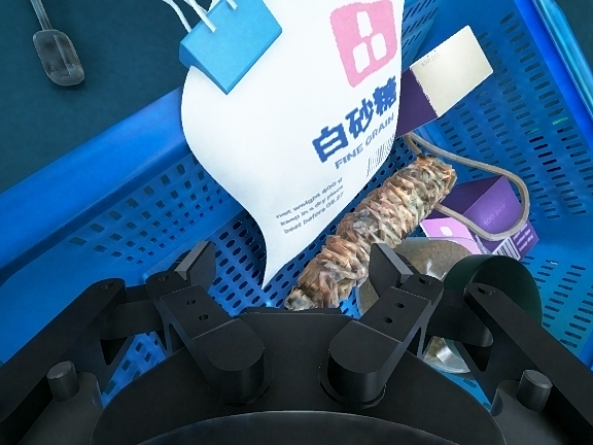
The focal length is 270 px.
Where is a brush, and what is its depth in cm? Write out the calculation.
Pixel: (61, 46)
Endpoints: (37, 49), (67, 36)
Apparent size = sqrt((67 - 37)**2 + (49 - 36)**2) = 33 px
Physical size ~ 1.9 cm
Distance from the camera = focal length * physical size / apparent size = 270 * 1.9 / 33 = 15.5 cm
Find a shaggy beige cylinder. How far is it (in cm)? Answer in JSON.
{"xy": [370, 223], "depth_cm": 19.2}
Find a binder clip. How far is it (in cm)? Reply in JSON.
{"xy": [233, 46], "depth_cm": 8.7}
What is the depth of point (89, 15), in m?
0.182
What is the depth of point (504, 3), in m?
0.180
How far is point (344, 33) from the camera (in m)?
0.108
